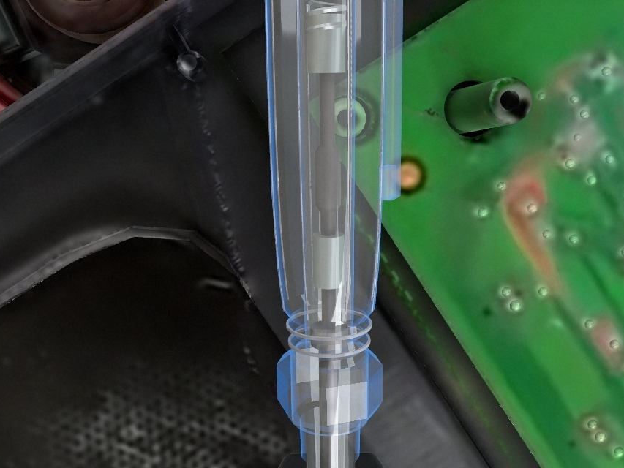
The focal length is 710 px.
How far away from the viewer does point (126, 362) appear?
12.9cm

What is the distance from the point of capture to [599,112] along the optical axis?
0.115 meters

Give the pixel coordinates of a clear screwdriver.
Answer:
(326, 221)

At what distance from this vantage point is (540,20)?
0.114 metres

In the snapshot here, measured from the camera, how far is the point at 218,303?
128 millimetres

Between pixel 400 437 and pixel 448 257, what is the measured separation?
0.036 meters

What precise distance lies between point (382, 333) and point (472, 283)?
0.064 ft

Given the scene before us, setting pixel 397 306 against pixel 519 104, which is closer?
pixel 519 104

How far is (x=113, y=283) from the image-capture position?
12.7cm

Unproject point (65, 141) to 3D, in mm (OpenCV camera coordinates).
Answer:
(-42, -16, 122)

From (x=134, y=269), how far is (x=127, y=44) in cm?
3.9

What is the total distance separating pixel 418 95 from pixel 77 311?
0.070m

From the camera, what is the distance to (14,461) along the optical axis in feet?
0.428

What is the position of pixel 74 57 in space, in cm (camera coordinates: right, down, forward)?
(-4.6, -3.5, 14.0)

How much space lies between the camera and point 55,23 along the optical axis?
0.131 meters

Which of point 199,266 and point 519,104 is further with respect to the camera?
point 199,266

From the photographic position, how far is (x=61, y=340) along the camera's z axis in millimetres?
128
